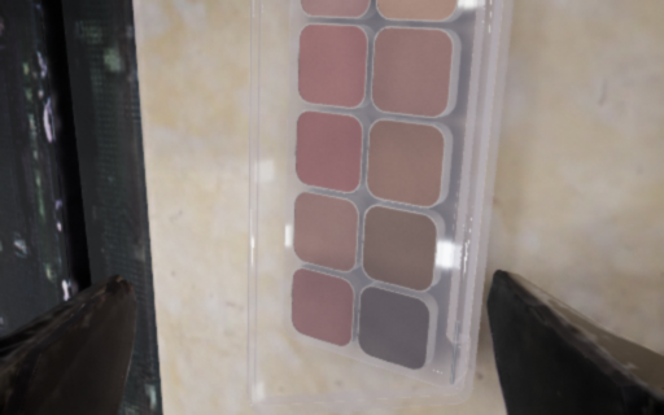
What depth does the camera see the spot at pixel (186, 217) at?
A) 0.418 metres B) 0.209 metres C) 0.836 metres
B
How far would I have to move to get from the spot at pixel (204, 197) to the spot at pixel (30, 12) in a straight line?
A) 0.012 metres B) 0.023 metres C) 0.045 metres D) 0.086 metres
D
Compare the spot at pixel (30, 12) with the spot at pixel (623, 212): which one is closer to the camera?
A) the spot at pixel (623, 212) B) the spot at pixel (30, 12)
A
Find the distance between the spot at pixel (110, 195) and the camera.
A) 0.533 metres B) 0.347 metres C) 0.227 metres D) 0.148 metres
C
